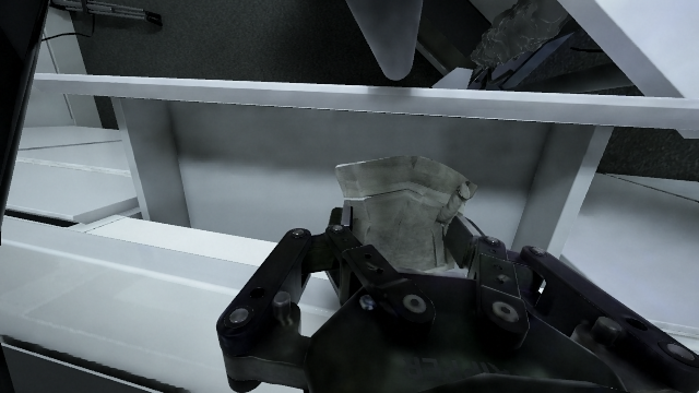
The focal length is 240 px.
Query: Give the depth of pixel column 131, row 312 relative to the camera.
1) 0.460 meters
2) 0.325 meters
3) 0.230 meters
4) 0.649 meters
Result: 3
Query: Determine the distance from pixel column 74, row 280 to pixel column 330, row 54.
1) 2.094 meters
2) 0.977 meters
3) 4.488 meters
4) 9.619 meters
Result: 2
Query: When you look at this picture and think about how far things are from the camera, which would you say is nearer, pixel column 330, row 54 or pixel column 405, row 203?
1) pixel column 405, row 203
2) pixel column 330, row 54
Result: 1
